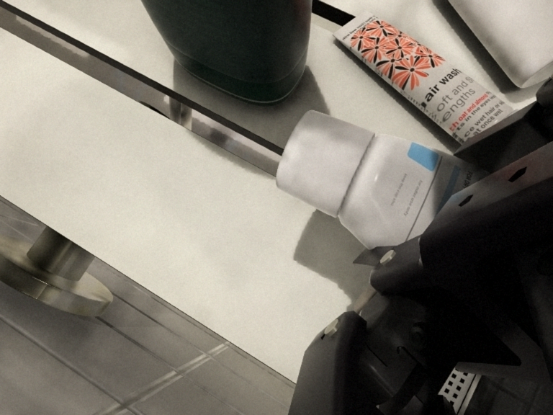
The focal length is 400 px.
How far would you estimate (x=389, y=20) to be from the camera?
22.3cm

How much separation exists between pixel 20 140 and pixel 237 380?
0.683 feet

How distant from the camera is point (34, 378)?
0.143 metres

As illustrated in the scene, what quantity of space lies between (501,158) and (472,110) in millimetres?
77

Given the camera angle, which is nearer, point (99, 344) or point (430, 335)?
point (430, 335)

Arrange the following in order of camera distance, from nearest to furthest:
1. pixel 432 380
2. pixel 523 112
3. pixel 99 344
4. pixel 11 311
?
1. pixel 432 380
2. pixel 523 112
3. pixel 11 311
4. pixel 99 344

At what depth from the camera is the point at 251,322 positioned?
0.188 metres

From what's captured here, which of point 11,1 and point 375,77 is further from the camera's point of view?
point 11,1

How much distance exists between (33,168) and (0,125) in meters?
0.034

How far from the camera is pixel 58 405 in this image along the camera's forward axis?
13.6cm

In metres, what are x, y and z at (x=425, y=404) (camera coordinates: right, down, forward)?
(0.026, 0.035, 0.070)

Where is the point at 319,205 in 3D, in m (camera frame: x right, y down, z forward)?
(0.013, -0.001, 0.122)

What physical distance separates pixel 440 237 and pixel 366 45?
17.6cm

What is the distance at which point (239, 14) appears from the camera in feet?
0.466

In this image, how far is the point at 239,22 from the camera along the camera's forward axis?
0.479 feet

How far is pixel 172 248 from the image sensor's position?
7.80 inches

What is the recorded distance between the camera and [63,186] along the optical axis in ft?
0.686

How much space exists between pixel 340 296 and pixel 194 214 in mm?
83

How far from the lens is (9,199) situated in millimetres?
209

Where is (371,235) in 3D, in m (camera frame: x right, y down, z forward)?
(0.027, 0.008, 0.115)

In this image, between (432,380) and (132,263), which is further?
(132,263)

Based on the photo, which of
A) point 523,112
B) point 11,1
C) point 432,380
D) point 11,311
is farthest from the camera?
point 11,1

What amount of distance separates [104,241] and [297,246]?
0.097 m
